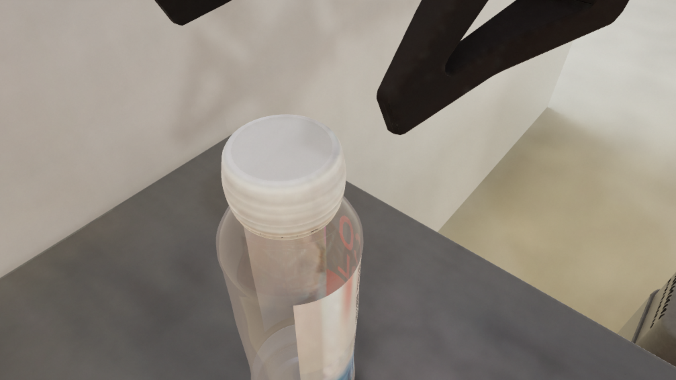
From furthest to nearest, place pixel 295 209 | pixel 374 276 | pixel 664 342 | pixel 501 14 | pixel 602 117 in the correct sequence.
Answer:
pixel 602 117 → pixel 664 342 → pixel 374 276 → pixel 295 209 → pixel 501 14

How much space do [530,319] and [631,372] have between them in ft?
0.213

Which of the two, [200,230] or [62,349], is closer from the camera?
[62,349]

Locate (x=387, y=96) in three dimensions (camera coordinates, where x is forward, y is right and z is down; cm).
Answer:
(8.7, 0.9, -1.8)

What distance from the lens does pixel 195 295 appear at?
13.12 inches

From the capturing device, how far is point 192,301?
0.329 meters

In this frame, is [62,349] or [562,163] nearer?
[62,349]

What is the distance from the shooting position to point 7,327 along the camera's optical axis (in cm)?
31.3

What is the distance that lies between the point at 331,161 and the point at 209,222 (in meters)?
0.261

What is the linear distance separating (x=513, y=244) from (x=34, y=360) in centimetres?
124.7

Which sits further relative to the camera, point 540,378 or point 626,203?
point 626,203

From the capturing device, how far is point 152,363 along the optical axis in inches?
11.68

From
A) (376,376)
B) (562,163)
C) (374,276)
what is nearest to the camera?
(376,376)

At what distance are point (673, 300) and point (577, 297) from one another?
43.2 centimetres

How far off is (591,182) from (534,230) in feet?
1.068

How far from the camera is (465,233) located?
4.457 feet

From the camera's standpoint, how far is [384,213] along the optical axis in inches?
15.42

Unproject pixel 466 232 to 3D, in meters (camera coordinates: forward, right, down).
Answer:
(1.360, 0.375, 0.125)

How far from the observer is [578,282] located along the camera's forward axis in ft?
4.067

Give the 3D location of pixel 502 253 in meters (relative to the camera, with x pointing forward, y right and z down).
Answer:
(1.307, 0.462, 0.178)

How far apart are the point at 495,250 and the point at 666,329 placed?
574 millimetres

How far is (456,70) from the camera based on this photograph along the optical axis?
9.8 centimetres

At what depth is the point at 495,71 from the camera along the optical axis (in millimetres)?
110
